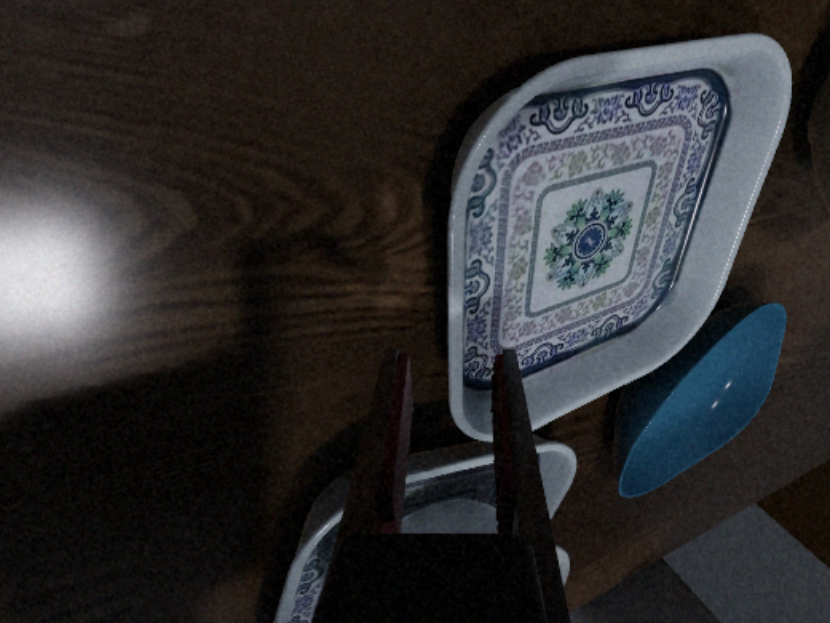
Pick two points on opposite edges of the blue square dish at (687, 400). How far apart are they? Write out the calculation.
Physical size: about 13.9 cm
Edges: (612, 466), (786, 324)
Apparent size = sqrt((786 - 612)^2 + (466 - 324)^2) = 225 px
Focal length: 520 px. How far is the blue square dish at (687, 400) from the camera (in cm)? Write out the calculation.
Depth = focal length * physical size / apparent size = 520 * 13.9 / 225 = 32.1 cm
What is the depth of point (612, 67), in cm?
14.4
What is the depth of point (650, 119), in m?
0.190
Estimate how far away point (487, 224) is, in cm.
17.6
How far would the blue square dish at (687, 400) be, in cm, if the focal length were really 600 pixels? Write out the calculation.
Depth = focal length * physical size / apparent size = 600 * 13.9 / 225 = 37.1 cm
